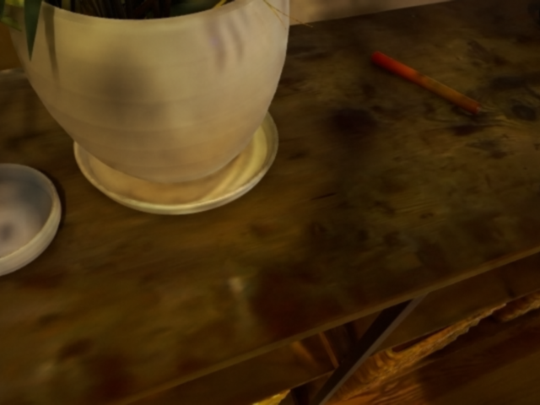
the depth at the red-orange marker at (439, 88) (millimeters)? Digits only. 431
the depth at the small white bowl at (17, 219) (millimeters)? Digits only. 303
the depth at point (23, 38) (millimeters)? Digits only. 217
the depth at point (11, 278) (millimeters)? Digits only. 281
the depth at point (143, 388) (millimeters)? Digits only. 246
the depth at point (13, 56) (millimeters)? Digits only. 428
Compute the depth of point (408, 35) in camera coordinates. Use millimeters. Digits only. 509
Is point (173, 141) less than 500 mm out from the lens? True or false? true
